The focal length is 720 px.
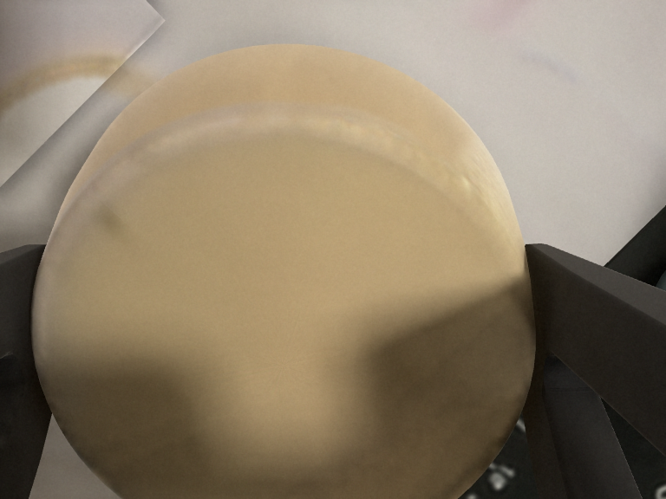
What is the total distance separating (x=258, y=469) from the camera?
84mm

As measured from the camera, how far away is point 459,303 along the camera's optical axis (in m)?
0.08

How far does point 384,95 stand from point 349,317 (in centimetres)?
2.5

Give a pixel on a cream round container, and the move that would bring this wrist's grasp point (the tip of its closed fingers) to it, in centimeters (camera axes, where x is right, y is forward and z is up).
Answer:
(357, 243), offset (0.8, -1.8, 0.6)

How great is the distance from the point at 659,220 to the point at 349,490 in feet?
0.37

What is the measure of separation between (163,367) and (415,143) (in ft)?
0.12

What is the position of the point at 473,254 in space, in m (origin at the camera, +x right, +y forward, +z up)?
(0.015, 0.074, 0.000)

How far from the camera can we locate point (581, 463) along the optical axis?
0.07 meters

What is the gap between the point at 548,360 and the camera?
80 millimetres

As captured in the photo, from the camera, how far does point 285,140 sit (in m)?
0.07

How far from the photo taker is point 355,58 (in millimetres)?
91

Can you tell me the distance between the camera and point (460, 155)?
0.08m

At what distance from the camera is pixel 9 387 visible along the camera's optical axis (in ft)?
0.26

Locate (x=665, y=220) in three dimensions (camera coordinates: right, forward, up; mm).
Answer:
(75, 163, 7)
